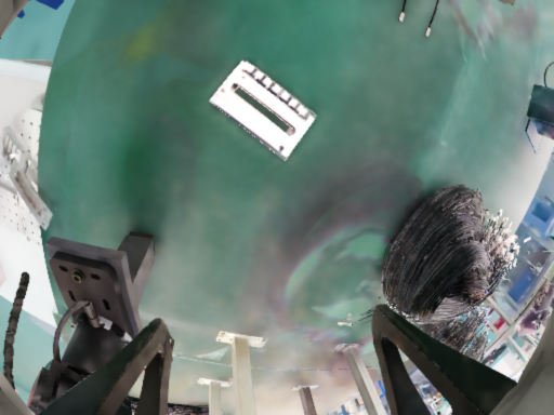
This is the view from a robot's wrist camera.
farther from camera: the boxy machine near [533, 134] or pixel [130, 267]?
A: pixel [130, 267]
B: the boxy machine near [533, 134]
B
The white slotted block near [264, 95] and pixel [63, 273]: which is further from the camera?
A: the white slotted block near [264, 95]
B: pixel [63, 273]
A
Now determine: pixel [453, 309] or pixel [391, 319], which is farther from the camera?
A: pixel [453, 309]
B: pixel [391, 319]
A
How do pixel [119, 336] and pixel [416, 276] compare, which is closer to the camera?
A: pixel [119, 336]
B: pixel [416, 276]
A
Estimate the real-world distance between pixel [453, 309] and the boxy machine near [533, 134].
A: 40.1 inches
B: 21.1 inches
B
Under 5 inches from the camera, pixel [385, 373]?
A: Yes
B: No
A
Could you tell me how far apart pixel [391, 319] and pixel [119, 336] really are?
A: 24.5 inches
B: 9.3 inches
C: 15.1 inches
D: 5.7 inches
B
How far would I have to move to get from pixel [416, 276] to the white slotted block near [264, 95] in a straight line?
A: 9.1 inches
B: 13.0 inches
B
